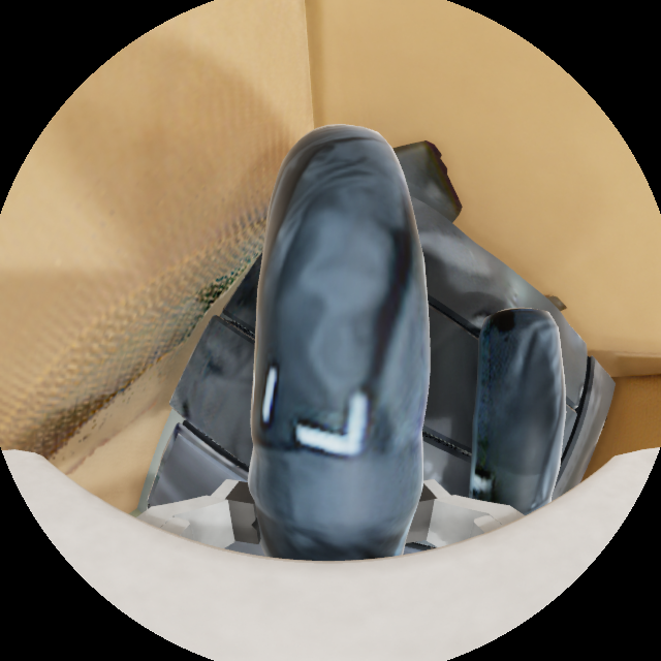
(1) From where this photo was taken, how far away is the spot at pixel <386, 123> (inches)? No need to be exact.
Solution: Roughly 4 in.
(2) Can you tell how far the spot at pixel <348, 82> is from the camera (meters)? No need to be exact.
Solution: Roughly 0.08 m.
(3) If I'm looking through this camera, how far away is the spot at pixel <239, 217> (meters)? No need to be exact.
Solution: Roughly 0.12 m.
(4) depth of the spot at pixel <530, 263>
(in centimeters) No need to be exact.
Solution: Roughly 12 cm.
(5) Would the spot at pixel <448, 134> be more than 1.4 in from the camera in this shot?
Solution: Yes.
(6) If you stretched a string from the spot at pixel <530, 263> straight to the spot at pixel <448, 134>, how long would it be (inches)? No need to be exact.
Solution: Roughly 4 in.
